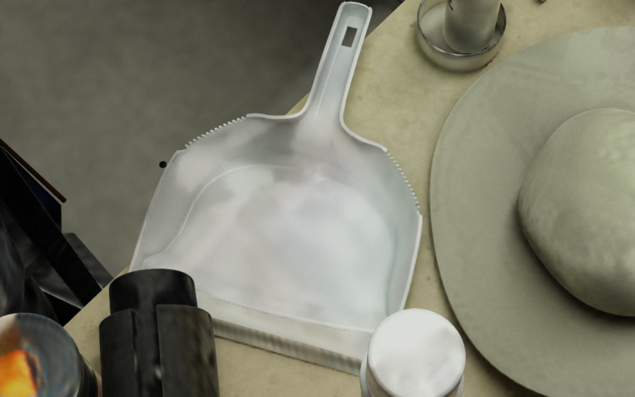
What's the depth to the spot at pixel (496, 188)?
a. 155.3 in b. 37.4 in c. 76.2 in
Answer: b. 37.4 in
Which is the more distant of the spot at pixel (95, 271) and the spot at pixel (496, 182)?
a. the spot at pixel (95, 271) b. the spot at pixel (496, 182)
Answer: a. the spot at pixel (95, 271)
Is the camera closer to the spot at pixel (113, 272) than to the spot at pixel (503, 44)?
a. No b. Yes
Answer: a. No
Distance of the spot at pixel (544, 50) from the lens?
a. 21.0 in b. 38.8 in
Answer: b. 38.8 in
Distance of the white dustpan at (272, 189) from the lens?
a. 77.3 in b. 38.4 in c. 19.1 in d. 155.6 in
Answer: b. 38.4 in
